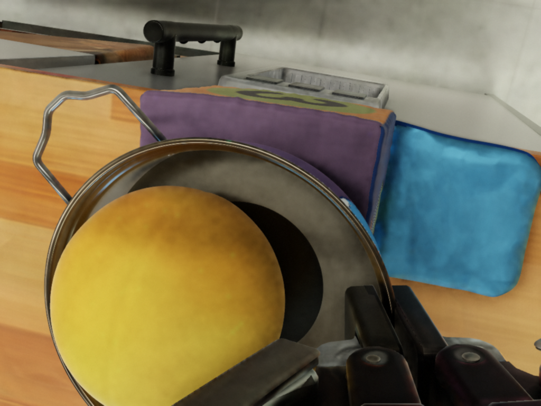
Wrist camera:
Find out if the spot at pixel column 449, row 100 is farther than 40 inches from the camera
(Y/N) N
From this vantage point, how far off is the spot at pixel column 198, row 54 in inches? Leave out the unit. 31.9
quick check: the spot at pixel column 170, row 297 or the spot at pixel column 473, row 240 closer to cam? spot at pixel column 170, row 297
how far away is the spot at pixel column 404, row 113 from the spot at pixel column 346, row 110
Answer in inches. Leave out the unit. 9.3
